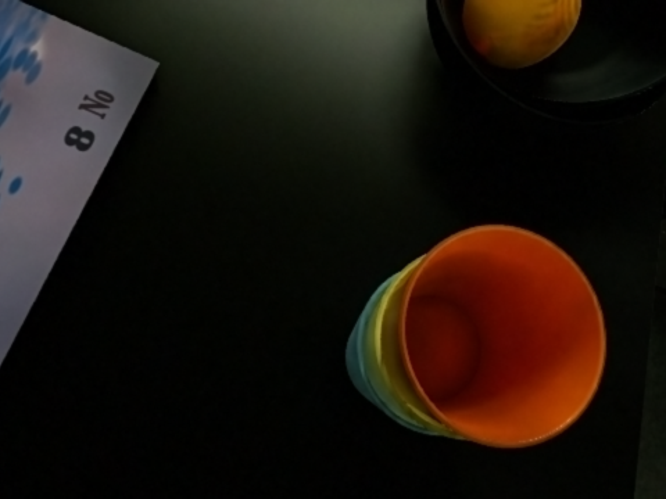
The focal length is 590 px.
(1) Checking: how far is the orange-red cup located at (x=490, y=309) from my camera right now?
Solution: 27.1 cm
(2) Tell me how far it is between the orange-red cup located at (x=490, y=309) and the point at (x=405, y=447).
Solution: 11.2 cm
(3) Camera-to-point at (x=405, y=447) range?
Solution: 33.7 cm
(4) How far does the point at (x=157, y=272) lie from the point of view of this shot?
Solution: 33.5 cm
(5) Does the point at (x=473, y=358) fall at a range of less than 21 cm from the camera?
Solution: no
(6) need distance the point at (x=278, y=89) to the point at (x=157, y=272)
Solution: 13.5 cm
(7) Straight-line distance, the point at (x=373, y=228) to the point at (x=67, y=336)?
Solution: 18.1 cm
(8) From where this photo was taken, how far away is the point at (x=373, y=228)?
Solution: 36.4 cm
